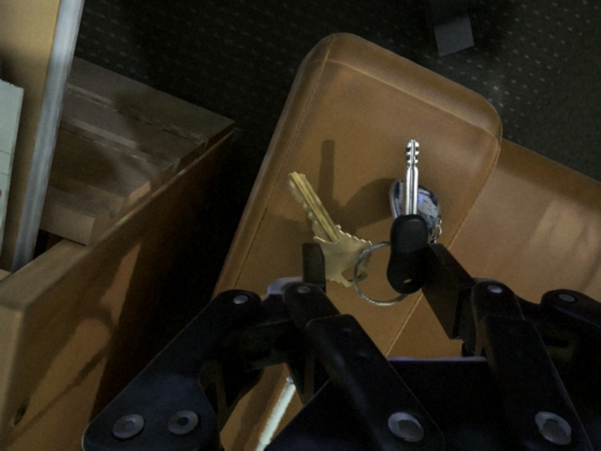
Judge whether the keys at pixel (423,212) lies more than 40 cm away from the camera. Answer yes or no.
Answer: No.
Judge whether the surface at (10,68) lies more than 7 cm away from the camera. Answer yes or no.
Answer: Yes.
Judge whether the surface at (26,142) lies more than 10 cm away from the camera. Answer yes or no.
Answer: Yes.
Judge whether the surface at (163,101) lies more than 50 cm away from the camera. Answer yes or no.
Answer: Yes.
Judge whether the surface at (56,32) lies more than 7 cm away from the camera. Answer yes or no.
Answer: Yes.
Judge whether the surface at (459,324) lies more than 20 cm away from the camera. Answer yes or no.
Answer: No.
